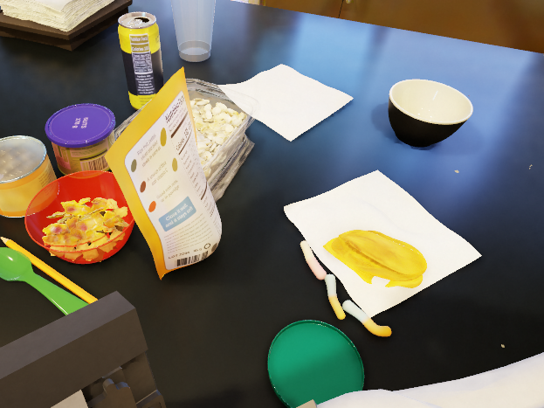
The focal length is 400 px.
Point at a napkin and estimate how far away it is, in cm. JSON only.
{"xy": [321, 217], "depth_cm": 48.3}
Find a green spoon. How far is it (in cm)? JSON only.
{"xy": [18, 269], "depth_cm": 43.1}
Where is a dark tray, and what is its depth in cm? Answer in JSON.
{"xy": [44, 36], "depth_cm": 78.6}
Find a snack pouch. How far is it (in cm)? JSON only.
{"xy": [180, 209], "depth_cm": 37.5}
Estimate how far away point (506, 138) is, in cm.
61.8
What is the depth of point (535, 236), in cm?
48.3
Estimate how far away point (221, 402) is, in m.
0.35
